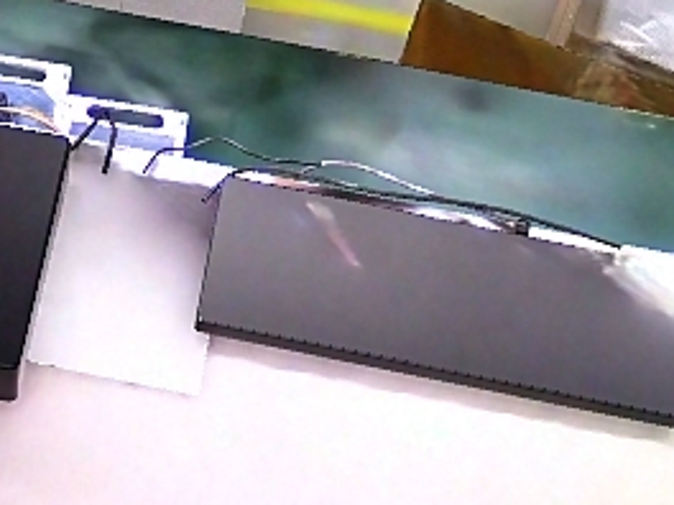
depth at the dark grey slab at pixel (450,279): 1.65 m.
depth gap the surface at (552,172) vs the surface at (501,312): 0.60 m.
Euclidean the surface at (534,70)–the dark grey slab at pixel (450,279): 1.04 m.
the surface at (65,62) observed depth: 2.21 m.
